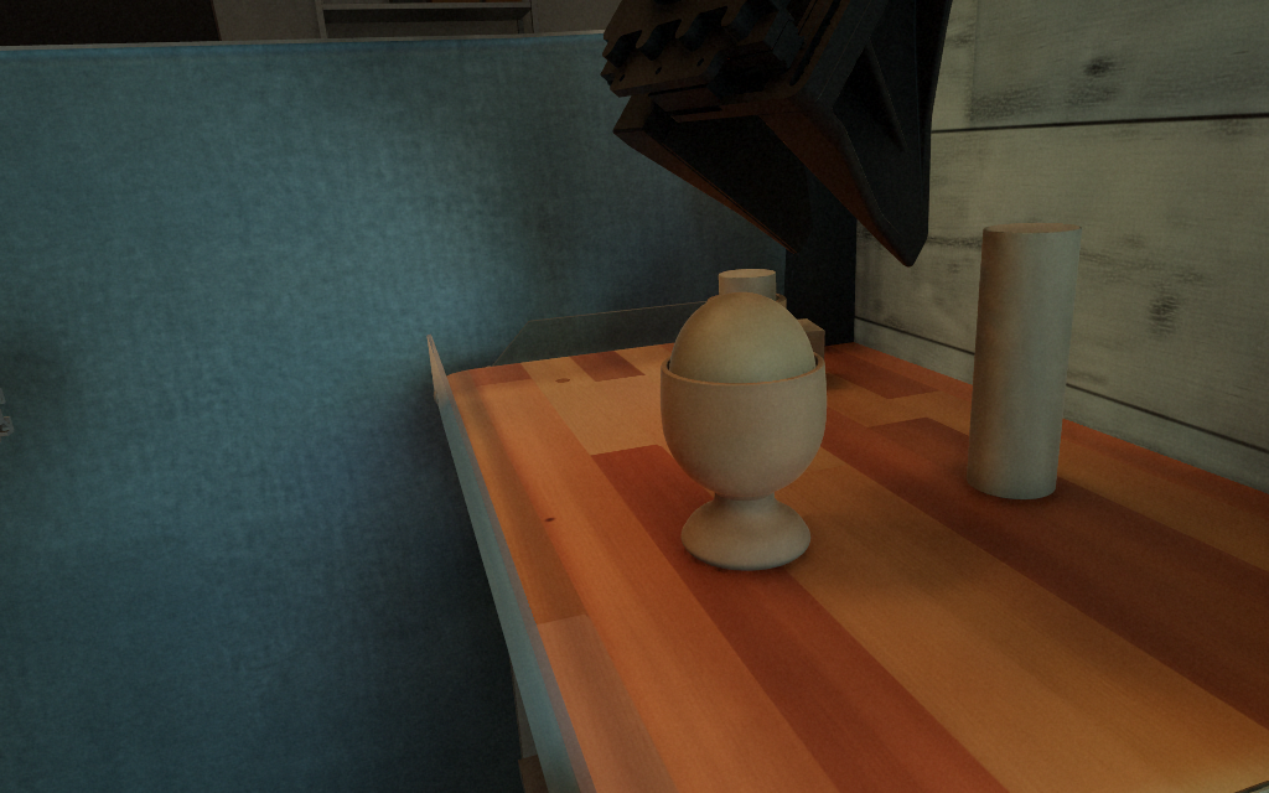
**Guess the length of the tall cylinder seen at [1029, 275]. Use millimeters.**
91 mm

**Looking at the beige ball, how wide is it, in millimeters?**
37 mm

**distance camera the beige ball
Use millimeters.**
224 mm

